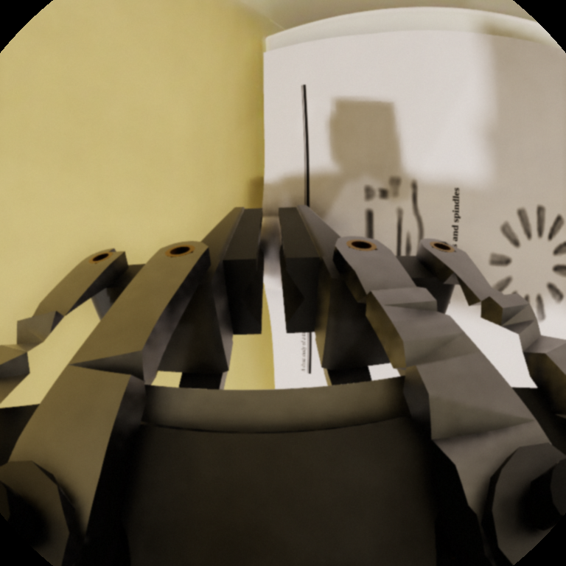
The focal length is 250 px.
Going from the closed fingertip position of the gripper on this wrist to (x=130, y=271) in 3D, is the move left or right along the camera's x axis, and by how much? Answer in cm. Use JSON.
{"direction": "left", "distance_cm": 2.8}

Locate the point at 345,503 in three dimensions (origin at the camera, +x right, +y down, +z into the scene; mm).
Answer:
(5, 17, 13)

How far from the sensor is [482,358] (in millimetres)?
19

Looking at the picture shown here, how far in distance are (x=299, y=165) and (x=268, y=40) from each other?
9.6cm

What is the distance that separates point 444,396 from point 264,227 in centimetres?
9.9

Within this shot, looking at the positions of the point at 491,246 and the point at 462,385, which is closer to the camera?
the point at 462,385

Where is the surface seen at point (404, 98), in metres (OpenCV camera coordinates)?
(0.053, -0.080, 0.079)

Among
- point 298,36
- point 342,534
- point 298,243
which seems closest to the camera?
point 342,534

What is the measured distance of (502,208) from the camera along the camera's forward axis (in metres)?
0.071

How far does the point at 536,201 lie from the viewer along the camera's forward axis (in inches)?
2.41

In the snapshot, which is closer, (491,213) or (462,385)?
(462,385)

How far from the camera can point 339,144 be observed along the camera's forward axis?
98 mm

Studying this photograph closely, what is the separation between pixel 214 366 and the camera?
53mm

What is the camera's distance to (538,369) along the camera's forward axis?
0.72 inches

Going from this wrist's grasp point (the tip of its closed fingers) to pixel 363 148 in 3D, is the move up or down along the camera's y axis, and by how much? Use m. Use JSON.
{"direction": "up", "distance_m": 0.038}

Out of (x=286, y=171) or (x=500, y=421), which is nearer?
(x=500, y=421)

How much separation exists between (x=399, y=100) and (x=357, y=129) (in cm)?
2.4

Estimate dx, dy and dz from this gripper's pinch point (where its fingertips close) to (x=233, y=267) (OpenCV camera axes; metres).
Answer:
(-0.006, 0.017, -0.049)

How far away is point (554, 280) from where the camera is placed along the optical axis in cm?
6.2

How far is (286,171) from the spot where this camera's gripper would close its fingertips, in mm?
33

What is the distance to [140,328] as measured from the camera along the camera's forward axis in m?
0.025

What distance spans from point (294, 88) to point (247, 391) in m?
0.130

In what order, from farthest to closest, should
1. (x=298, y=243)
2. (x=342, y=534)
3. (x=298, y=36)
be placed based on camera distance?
1. (x=298, y=36)
2. (x=298, y=243)
3. (x=342, y=534)

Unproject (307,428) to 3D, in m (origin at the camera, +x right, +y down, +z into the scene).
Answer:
(0.002, 0.014, 0.021)

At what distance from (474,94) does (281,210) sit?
102 mm

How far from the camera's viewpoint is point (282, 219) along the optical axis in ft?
0.277
